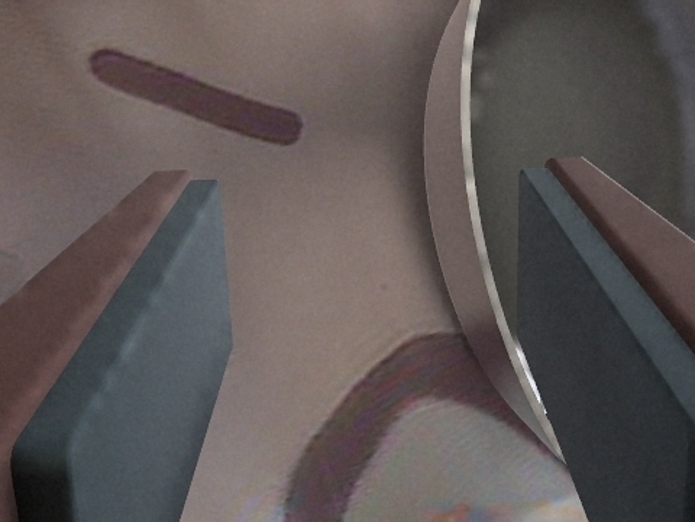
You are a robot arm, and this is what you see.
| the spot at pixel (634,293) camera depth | 7.0 cm. |
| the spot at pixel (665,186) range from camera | 21.2 cm. |
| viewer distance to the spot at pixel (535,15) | 20.5 cm. |
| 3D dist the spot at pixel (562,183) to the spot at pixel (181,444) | 4.5 cm. |
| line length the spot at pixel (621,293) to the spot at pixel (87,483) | 3.8 cm. |
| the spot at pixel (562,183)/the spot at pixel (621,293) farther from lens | The spot at pixel (562,183). |
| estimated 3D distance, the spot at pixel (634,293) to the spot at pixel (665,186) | 15.1 cm. |
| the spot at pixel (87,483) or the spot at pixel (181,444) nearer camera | The spot at pixel (87,483). |
